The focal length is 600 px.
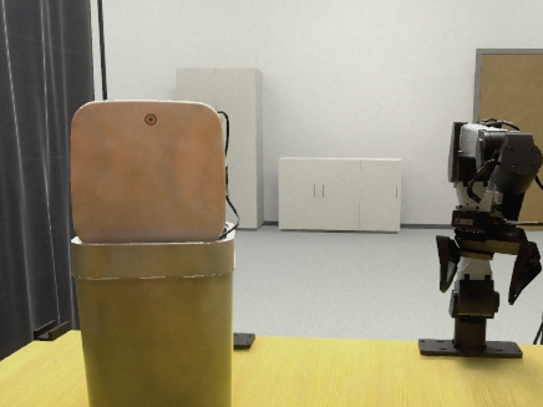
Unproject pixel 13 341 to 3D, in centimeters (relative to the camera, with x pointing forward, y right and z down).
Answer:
(188.4, -77.8, 42.2)

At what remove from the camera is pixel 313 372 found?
1077mm

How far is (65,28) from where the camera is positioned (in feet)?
7.46

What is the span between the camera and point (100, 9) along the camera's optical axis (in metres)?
2.52

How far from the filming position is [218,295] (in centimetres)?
82.4

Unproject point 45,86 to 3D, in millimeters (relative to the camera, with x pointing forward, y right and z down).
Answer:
(2134, -757, -393)

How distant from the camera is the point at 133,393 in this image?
0.83 meters

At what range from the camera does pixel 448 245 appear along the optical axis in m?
0.86

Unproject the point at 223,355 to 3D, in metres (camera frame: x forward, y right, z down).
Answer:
(0.844, -0.066, 0.215)

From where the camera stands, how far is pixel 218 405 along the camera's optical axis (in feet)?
2.78

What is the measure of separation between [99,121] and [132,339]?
0.958ft

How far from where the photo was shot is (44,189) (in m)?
2.08

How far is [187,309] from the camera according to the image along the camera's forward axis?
0.81m
